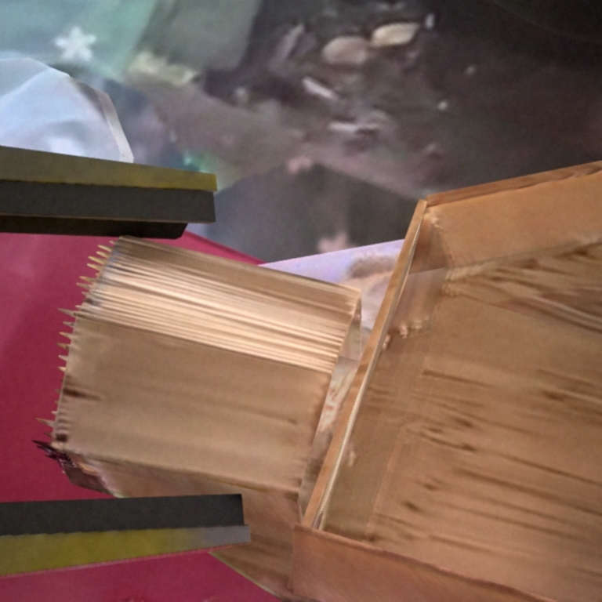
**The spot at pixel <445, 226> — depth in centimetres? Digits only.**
55.0

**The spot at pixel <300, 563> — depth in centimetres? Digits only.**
52.3

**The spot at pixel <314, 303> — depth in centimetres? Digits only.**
52.8

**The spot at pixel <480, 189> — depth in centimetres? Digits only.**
52.9

